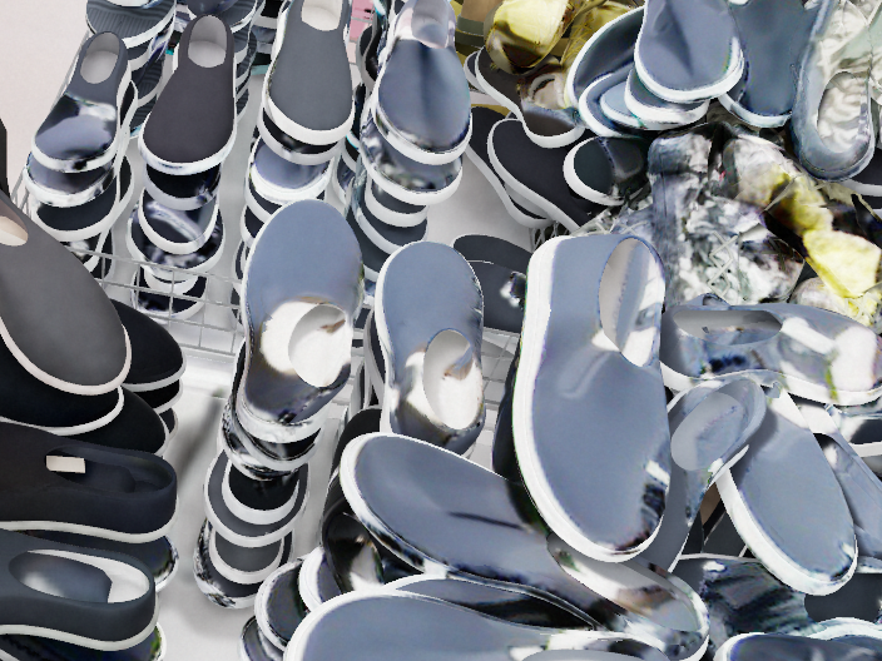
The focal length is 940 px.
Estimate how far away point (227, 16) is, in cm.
122.9
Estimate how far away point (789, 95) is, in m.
1.04
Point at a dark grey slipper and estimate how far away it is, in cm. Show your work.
Location: (306, 113)
Edge pixels: (268, 70), (350, 70)
Size in the image = 350 - 268 = 82 px
Physical size: about 8.8 cm
Distance from the camera = focal length * physical size / size in the image = 940 * 8.8 / 82 = 100.9 cm
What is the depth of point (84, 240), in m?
1.13
